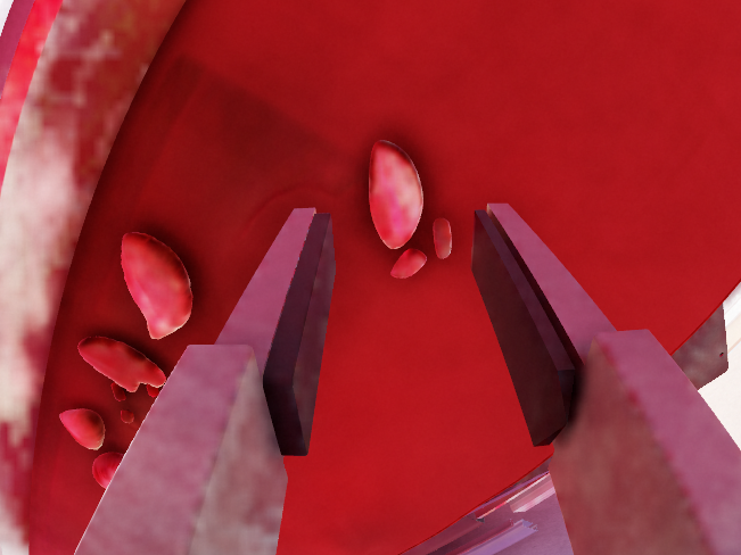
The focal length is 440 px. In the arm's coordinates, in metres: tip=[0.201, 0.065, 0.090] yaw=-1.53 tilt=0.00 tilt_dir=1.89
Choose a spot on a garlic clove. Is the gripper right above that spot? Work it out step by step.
Garlic clove: pixel (398, 212)
Spot straight below the gripper: (396, 194)
Offset right in the image ~ 0.001 m
Offset up in the image ~ -0.005 m
Image right, in the arm's axes = (cos(yaw), sin(yaw)) = (cos(-1.53), sin(-1.53)) = (0.041, -0.999)
Image up, in the arm's axes = (-sin(yaw), cos(yaw)) = (0.999, 0.041)
Move = offset right * image right + offset up * image up = 0.001 * (0.041, -0.999) + (-0.005) * (0.999, 0.041) = (-0.005, -0.001) m
Goal = tip + move = (0.201, 0.065) + (-0.005, -0.001) = (0.196, 0.064) m
Distance to move = sqrt((-0.005)**2 + (-0.001)**2) = 0.005 m
Lined up (within 0.02 m)? 0.005 < 0.02, so yes
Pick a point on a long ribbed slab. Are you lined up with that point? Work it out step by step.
Long ribbed slab: pixel (65, 115)
Spot straight below the gripper: (396, 194)
Offset right in the image ~ -0.070 m
Offset up in the image ~ 0.031 m
Image right, in the arm's axes = (cos(yaw), sin(yaw)) = (cos(-1.53), sin(-1.53)) = (0.041, -0.999)
Image up, in the arm's axes = (-sin(yaw), cos(yaw)) = (0.999, 0.041)
Move = offset right * image right + offset up * image up = -0.070 * (0.041, -0.999) + 0.031 * (0.999, 0.041) = (0.028, 0.071) m
Goal = tip + move = (0.201, 0.065) + (0.028, 0.071) = (0.229, 0.136) m
Distance to move = sqrt(0.028**2 + 0.071**2) = 0.076 m
Lined up (within 0.02 m)? 0.076 >= 0.02, so no
